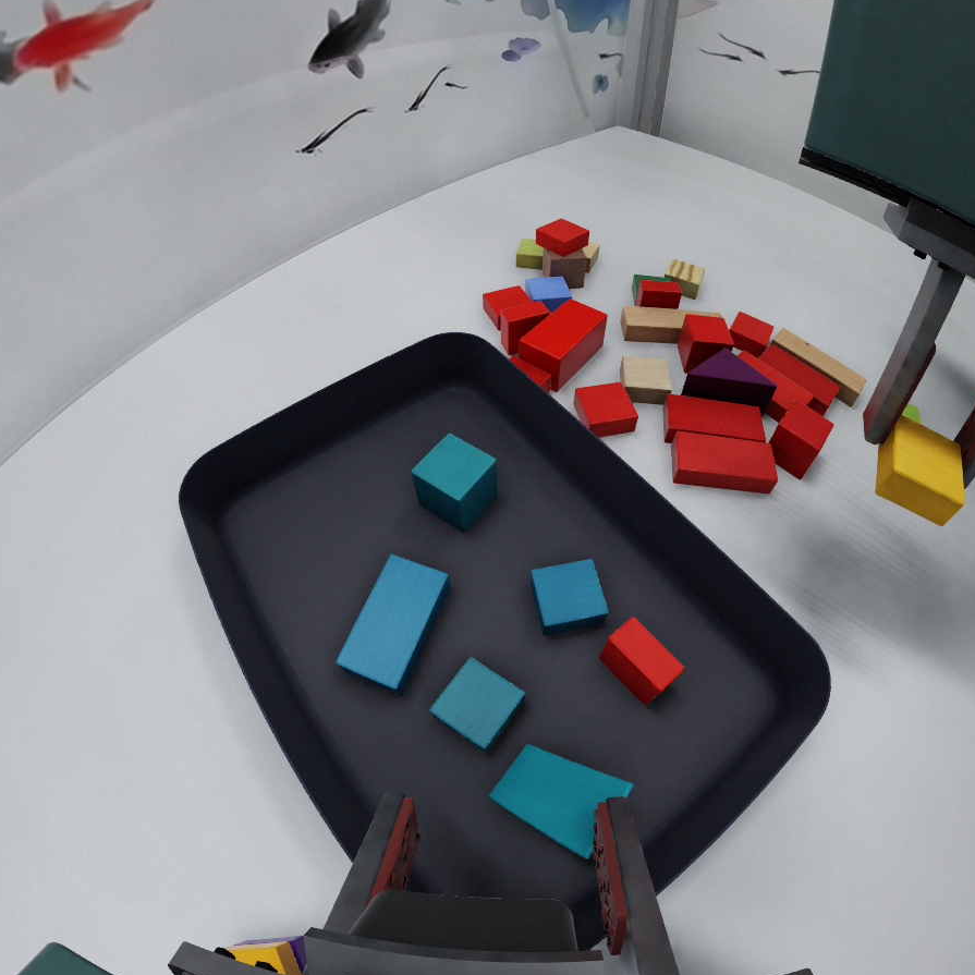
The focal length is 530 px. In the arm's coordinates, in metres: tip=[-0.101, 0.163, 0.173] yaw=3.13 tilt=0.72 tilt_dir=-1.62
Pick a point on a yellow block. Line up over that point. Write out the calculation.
Yellow block: pixel (936, 486)
Where the gripper would land: (508, 819)
Offset right in the picture ≈ 0.132 m
Offset up in the picture ≈ 0.079 m
Picture right, in the arm's axes = (cos(yaw), sin(yaw)) = (cos(3.13), sin(3.13)) = (-1.000, 0.012)
Picture up, in the arm's axes = (-sin(yaw), cos(yaw)) = (-0.012, -1.000)
Move = offset right × picture right + offset up × picture up = 0.132 × (-1.000, 0.012) + 0.079 × (-0.012, -1.000) = (-0.133, -0.077) m
Goal = tip + move = (-0.101, 0.163) + (-0.133, -0.077) = (-0.234, 0.086) m
Distance to move = √((-0.133)² + (-0.077)²) = 0.154 m
Lined up already (within 0.02 m)? 0.154 ≥ 0.02, so no
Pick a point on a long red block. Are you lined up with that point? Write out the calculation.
Long red block: pixel (573, 334)
Where the gripper would land: (508, 819)
Offset right in the picture ≈ 0.033 m
Offset up in the picture ≈ 0.259 m
Picture right, in the arm's axes = (cos(yaw), sin(yaw)) = (cos(3.13), sin(3.13)) = (-1.000, 0.012)
Picture up, in the arm's axes = (-sin(yaw), cos(yaw)) = (-0.012, -1.000)
Move = offset right × picture right + offset up × picture up = 0.033 × (-1.000, 0.012) + 0.259 × (-0.012, -1.000) = (-0.036, -0.259) m
Goal = tip + move = (-0.101, 0.163) + (-0.036, -0.259) = (-0.137, -0.096) m
Distance to move = √((-0.036)² + (-0.259)²) = 0.261 m
Lined up (within 0.02 m)? 0.261 ≥ 0.02, so no
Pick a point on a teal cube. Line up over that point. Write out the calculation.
Teal cube: pixel (453, 468)
Where the gripper would land: (508, 819)
Offset right in the picture ≈ -0.029 m
Offset up in the picture ≈ 0.152 m
Picture right, in the arm's axes = (cos(yaw), sin(yaw)) = (cos(3.13), sin(3.13)) = (-1.000, 0.012)
Picture up, in the arm's axes = (-sin(yaw), cos(yaw)) = (-0.012, -1.000)
Move = offset right × picture right + offset up × picture up = -0.029 × (-1.000, 0.012) + 0.152 × (-0.012, -1.000) = (0.027, -0.152) m
Goal = tip + move = (-0.101, 0.163) + (0.027, -0.152) = (-0.074, 0.011) m
Distance to move = √(0.027² + (-0.152)²) = 0.154 m
Lined up already (within 0.02 m)? 0.154 ≥ 0.02, so no
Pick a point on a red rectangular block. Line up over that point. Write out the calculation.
Red rectangular block: pixel (707, 416)
Where the gripper would land: (508, 819)
Offset right in the picture ≈ 0.112 m
Offset up in the picture ≈ 0.207 m
Picture right, in the arm's axes = (cos(yaw), sin(yaw)) = (cos(3.13), sin(3.13)) = (-1.000, 0.012)
Picture up, in the arm's axes = (-sin(yaw), cos(yaw)) = (-0.012, -1.000)
Move = offset right × picture right + offset up × picture up = 0.112 × (-1.000, 0.012) + 0.207 × (-0.012, -1.000) = (-0.114, -0.206) m
Goal = tip + move = (-0.101, 0.163) + (-0.114, -0.206) = (-0.215, -0.043) m
Distance to move = √((-0.114)² + (-0.206)²) = 0.235 m
Lined up already (within 0.02 m)? 0.235 ≥ 0.02, so no
